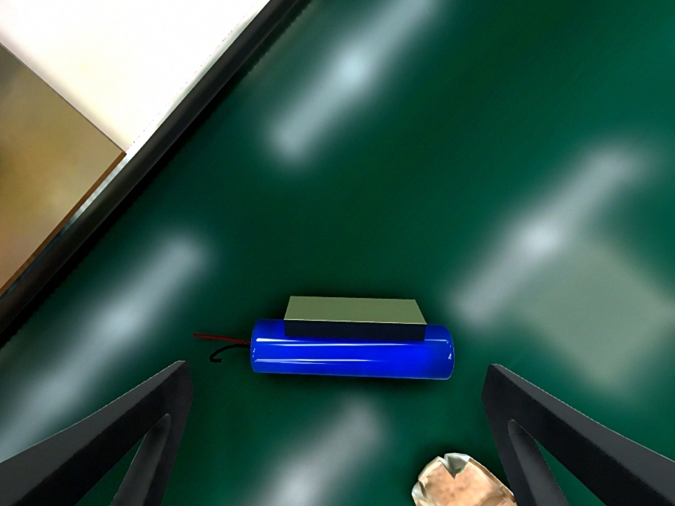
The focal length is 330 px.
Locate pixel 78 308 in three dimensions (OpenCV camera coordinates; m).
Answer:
(-0.103, 0.022, 0.127)

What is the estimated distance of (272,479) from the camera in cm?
13.1

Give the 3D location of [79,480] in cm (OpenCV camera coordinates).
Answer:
(-4.7, 4.1, 5.9)

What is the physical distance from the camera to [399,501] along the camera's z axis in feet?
0.432

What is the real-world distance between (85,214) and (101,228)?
13 mm

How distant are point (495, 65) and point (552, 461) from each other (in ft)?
0.491

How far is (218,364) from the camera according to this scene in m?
0.129

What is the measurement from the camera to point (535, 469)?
0.088m

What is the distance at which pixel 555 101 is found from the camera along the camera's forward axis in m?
0.127

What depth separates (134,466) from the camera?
8.4 cm

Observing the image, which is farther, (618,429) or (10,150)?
(618,429)

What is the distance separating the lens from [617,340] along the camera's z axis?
0.130 metres

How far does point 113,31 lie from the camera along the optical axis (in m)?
0.110

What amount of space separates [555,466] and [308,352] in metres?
0.104

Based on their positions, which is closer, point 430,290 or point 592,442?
point 592,442

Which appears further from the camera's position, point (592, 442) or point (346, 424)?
point (346, 424)

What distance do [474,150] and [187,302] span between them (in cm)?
12.4

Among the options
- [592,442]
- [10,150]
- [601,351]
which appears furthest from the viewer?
[601,351]

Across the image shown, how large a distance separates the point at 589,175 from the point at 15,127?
0.205 meters

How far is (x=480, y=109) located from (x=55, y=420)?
206 millimetres

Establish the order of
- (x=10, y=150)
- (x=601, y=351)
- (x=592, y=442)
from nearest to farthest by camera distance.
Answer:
(x=592, y=442), (x=10, y=150), (x=601, y=351)

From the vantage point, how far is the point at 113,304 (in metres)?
0.128

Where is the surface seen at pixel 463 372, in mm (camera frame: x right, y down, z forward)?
(47, 45, 130)
